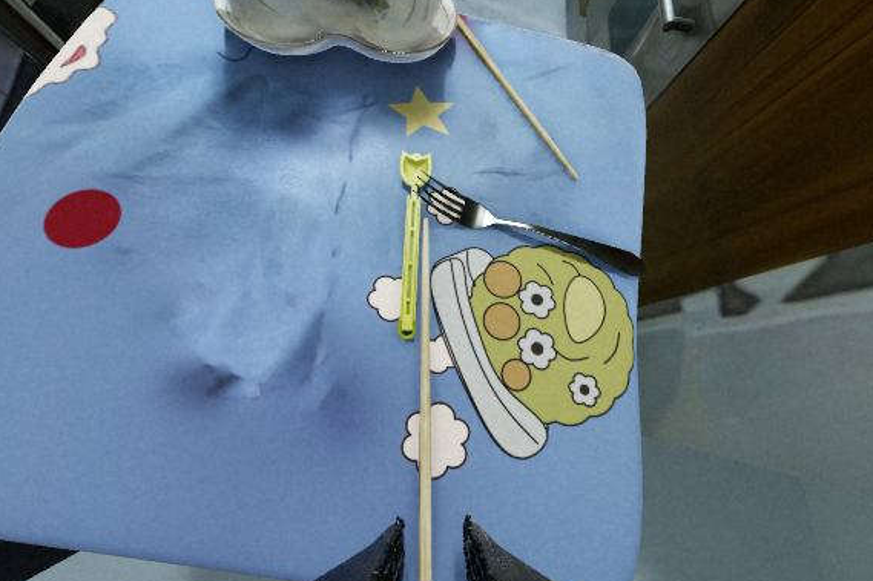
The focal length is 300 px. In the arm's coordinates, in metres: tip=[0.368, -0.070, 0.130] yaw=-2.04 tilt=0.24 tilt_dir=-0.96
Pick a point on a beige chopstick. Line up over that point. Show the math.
Beige chopstick: pixel (425, 419)
Going straight down, the gripper lands at: (427, 502)
Gap right in the picture ≈ -0.002 m
Gap up in the picture ≈ 0.043 m
Picture right, in the arm's axes = (cos(yaw), sin(yaw)) = (cos(-2.04), sin(-2.04)) = (-0.452, -0.892)
Picture up, in the arm's axes = (-sin(yaw), cos(yaw)) = (0.892, -0.452)
Move = gap right * picture right + gap up * picture up = -0.002 * (-0.452, -0.892) + 0.043 * (0.892, -0.452) = (0.039, -0.018) m
New position = tip + move = (0.368, -0.070) + (0.039, -0.018) = (0.407, -0.088) m
Distance to move = sqrt(0.039^2 + (-0.018)^2) = 0.043 m
Lined up before moving (within 0.02 m)? 0.043 >= 0.02, so no
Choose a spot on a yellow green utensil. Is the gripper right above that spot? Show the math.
Yellow green utensil: pixel (410, 290)
Going straight down, the gripper lands at: (427, 502)
Gap right in the picture ≈ -0.013 m
Gap up in the picture ≈ 0.123 m
Picture right, in the arm's axes = (cos(yaw), sin(yaw)) = (cos(-2.04), sin(-2.04)) = (-0.452, -0.892)
Picture up, in the arm's axes = (-sin(yaw), cos(yaw)) = (0.892, -0.452)
Move = gap right * picture right + gap up * picture up = -0.013 * (-0.452, -0.892) + 0.123 * (0.892, -0.452) = (0.116, -0.044) m
New position = tip + move = (0.368, -0.070) + (0.116, -0.044) = (0.484, -0.114) m
Distance to move = sqrt(0.116^2 + (-0.044)^2) = 0.124 m
Lined up (within 0.02 m)? 0.124 >= 0.02, so no
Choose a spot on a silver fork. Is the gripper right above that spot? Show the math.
Silver fork: pixel (479, 213)
Going straight down, the gripper lands at: (427, 502)
Gap right in the picture ≈ 0.038 m
Gap up in the picture ≈ 0.188 m
Picture right, in the arm's axes = (cos(yaw), sin(yaw)) = (cos(-2.04), sin(-2.04)) = (-0.452, -0.892)
Picture up, in the arm's axes = (-sin(yaw), cos(yaw)) = (0.892, -0.452)
Move = gap right * picture right + gap up * picture up = 0.038 * (-0.452, -0.892) + 0.188 * (0.892, -0.452) = (0.151, -0.119) m
New position = tip + move = (0.368, -0.070) + (0.151, -0.119) = (0.519, -0.189) m
Distance to move = sqrt(0.151^2 + (-0.119)^2) = 0.192 m
Lined up (within 0.02 m)? 0.192 >= 0.02, so no
